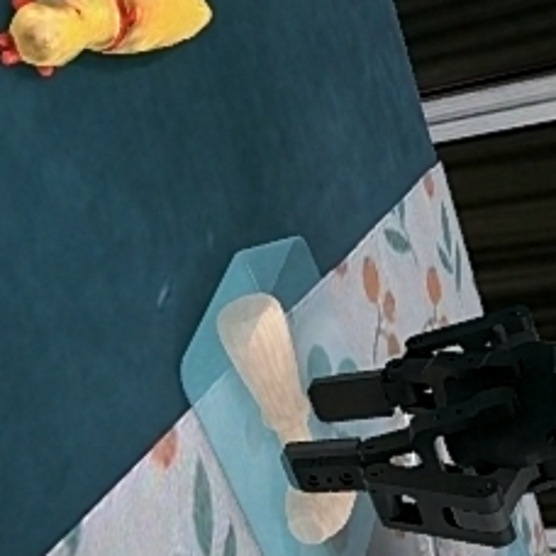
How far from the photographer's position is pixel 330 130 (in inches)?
28.49

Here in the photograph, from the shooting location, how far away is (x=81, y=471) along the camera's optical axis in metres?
0.440

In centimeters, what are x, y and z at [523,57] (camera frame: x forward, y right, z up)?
(117.1, 24.2, 21.9)

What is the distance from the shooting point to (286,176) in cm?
65.2

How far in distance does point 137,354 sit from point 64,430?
2.45 inches

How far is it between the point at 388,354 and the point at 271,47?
0.212 metres

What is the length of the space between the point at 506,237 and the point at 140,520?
0.860 metres

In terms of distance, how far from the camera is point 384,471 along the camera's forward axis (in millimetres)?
491

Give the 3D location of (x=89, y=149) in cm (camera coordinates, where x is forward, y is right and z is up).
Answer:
(47.4, -7.8, 5.3)

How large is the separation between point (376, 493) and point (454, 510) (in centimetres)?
3.4

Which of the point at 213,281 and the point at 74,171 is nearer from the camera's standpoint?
the point at 74,171

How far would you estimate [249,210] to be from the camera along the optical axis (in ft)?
1.980

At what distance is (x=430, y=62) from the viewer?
121.1 cm

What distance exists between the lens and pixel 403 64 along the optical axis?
2.888 feet

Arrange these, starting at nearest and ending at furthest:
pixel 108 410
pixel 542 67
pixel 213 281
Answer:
pixel 108 410
pixel 213 281
pixel 542 67

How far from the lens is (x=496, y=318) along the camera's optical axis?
0.564 metres
